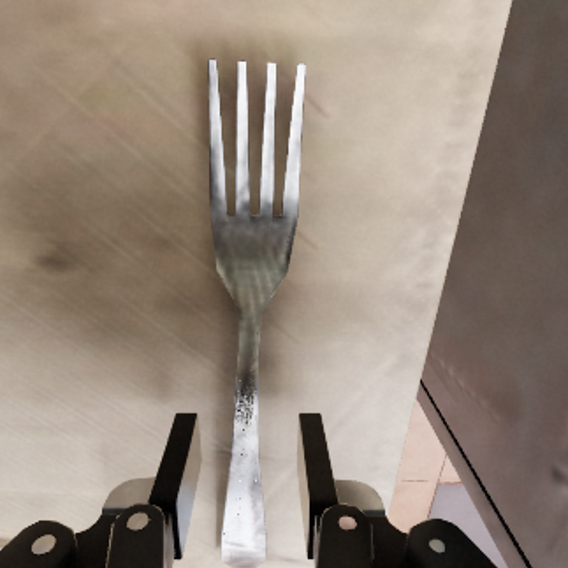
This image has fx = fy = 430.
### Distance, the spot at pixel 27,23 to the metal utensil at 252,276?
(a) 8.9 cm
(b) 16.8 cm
a

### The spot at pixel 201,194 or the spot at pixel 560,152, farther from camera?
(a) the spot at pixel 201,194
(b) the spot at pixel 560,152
b

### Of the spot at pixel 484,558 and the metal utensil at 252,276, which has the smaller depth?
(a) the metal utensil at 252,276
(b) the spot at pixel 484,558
b

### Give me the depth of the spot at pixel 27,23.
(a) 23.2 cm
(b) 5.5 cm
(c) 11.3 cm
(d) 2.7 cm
c

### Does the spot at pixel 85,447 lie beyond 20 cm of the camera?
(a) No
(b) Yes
a

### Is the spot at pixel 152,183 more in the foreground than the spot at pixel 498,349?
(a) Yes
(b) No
a

